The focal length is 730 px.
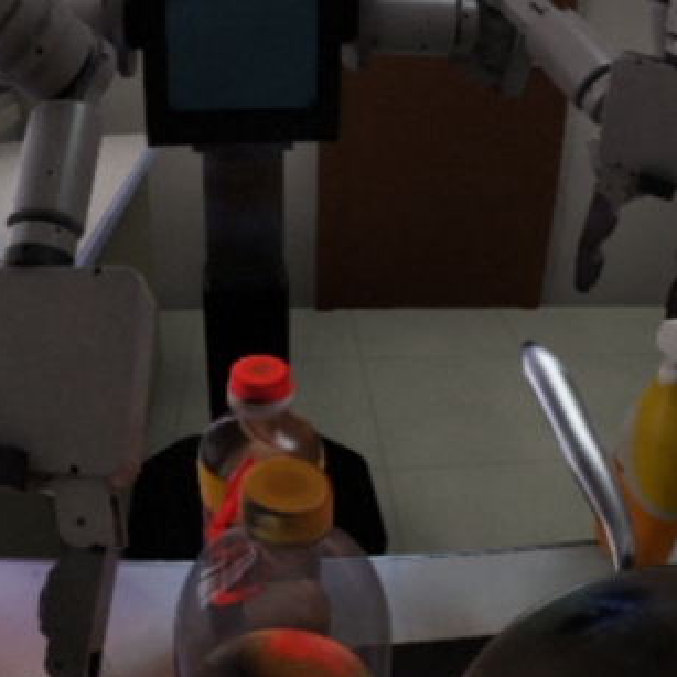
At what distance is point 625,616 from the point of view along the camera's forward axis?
0.355m

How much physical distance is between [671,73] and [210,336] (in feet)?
2.659

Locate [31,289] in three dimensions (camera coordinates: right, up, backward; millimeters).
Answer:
(-183, 30, -408)

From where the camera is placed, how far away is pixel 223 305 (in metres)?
1.163

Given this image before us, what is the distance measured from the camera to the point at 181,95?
38.48 inches

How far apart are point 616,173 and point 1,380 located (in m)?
0.655

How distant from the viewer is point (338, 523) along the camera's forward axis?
1.435 m

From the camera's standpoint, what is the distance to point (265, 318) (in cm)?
118.5

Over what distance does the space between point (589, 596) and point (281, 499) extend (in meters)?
0.216

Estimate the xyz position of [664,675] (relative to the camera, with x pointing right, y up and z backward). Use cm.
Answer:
(16.0, -16.2, -30.2)

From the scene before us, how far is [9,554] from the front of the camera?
87.7 cm

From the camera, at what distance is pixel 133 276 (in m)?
0.413

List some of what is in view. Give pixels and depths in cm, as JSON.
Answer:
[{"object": "large clear oil bottle", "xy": [301, 645], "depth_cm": 28.0}, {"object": "wok", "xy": [550, 398], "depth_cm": 51.3}]

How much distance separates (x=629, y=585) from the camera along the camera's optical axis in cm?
39.0
